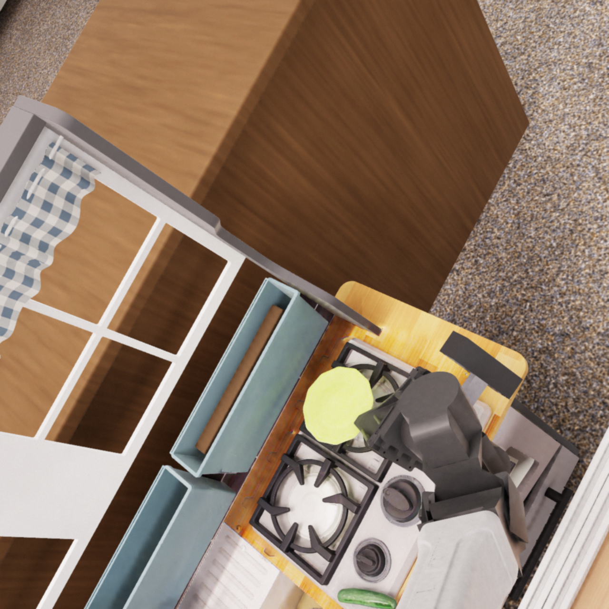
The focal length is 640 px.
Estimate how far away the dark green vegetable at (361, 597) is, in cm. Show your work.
True size ≈ 7.2 cm
Opposite edges: (337, 593), (396, 603)
Apparent size = √((396 − 337)² + (603 − 593)²) = 60 px
Depth = focal length × true size ÷ apparent size = 640 × 7.2 ÷ 60 = 76.8 cm
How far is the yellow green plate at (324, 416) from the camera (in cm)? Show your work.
True size ≈ 9.8 cm
Opposite edges: (318, 440), (355, 368)
Apparent size = √((355 − 318)² + (440 − 368)²) = 81 px
Depth = focal length × true size ÷ apparent size = 640 × 9.8 ÷ 81 = 77.4 cm
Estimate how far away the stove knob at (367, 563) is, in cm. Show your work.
True size ≈ 3.5 cm
Opposite edges: (360, 571), (382, 549)
Apparent size = √((382 − 360)² + (571 − 549)²) = 31 px
Depth = focal length × true size ÷ apparent size = 640 × 3.5 ÷ 31 = 72.3 cm
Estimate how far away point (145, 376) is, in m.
0.890
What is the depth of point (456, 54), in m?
1.149
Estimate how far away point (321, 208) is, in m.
1.034
